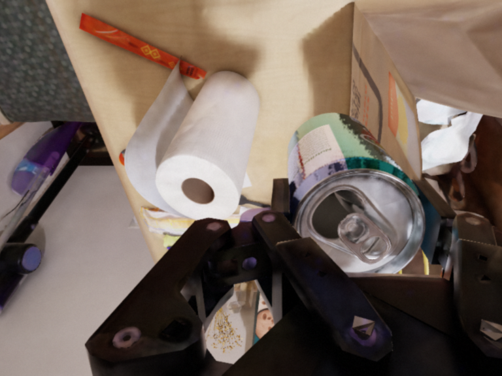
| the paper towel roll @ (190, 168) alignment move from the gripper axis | 14.8 centimetres left, then 8.0 centimetres down |
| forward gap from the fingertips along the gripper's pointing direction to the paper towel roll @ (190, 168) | 24.7 centimetres |
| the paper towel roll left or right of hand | left |
